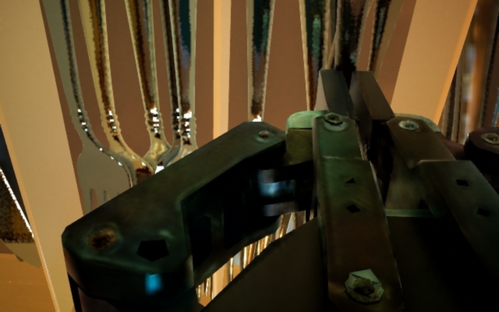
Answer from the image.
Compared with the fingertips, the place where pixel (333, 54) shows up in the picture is higher.
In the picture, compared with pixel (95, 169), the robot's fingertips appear higher.
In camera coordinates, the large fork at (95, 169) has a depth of 0.222 metres.
